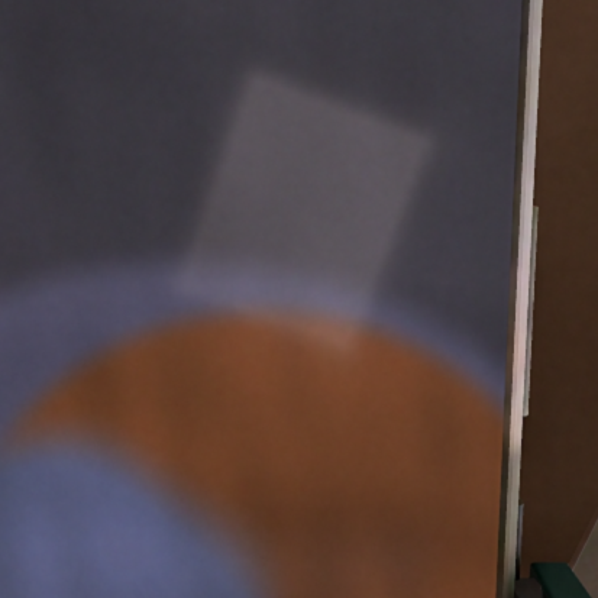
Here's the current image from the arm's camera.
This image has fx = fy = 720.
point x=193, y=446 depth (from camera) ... 7cm.
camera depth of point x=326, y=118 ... 7cm.
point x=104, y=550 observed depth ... 8cm.
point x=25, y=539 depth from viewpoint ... 8cm.
